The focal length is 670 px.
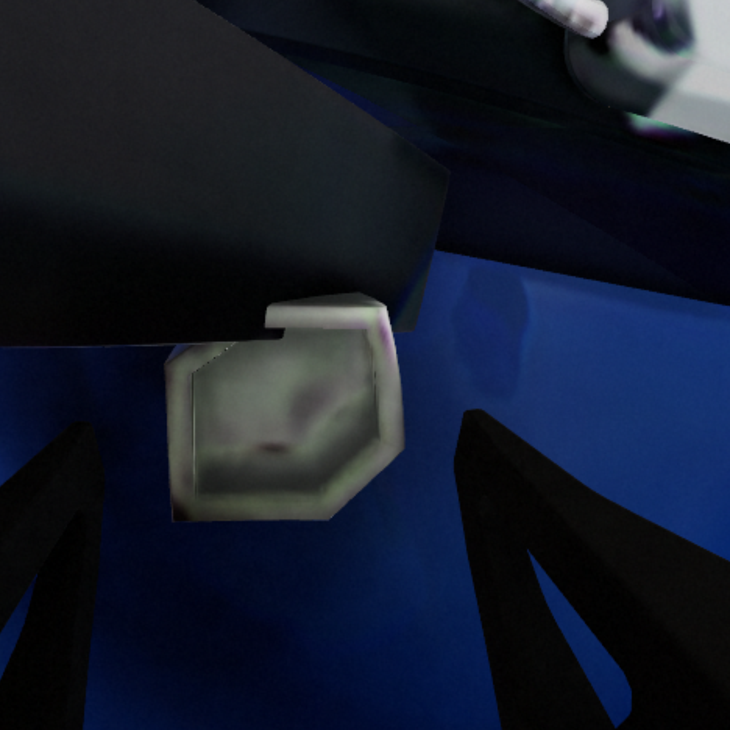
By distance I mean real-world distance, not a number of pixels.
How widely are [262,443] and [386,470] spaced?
6.3 centimetres

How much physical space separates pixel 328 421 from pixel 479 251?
87 millimetres

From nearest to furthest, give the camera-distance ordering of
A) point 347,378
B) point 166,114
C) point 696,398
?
point 166,114 → point 347,378 → point 696,398

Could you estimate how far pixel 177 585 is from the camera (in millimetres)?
177

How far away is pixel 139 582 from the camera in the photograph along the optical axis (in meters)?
0.176

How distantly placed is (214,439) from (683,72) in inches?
5.15

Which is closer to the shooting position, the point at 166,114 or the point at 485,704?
the point at 166,114

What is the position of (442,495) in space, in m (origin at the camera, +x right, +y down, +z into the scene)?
(0.021, 0.036, 0.180)

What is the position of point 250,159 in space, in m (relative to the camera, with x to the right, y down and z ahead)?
(-0.018, -0.031, 0.097)

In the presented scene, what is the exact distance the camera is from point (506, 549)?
0.337 ft

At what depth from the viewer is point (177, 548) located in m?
0.174

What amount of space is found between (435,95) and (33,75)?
0.132 m

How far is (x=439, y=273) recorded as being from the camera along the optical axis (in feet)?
0.543

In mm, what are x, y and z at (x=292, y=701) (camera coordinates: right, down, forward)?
(-20, 106, 191)

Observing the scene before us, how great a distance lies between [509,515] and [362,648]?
118mm

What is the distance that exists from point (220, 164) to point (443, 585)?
0.141 meters

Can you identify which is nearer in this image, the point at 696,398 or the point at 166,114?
the point at 166,114

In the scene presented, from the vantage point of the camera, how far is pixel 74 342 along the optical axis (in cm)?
7.6

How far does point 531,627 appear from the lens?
96 millimetres

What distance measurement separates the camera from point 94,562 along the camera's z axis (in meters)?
0.100

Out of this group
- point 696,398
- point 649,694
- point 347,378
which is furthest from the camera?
point 696,398

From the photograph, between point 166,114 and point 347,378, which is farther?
point 347,378

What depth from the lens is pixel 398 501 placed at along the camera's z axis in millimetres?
179
